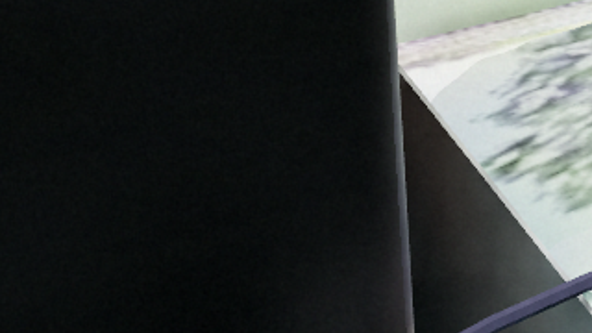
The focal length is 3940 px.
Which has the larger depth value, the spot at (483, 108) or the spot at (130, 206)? spot at (483, 108)
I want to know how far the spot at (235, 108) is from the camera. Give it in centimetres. 37.4
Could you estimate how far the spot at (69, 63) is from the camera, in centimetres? 36.7
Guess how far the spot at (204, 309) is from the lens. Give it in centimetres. 38.4
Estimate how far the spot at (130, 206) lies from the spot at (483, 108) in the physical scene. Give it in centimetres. 11.5
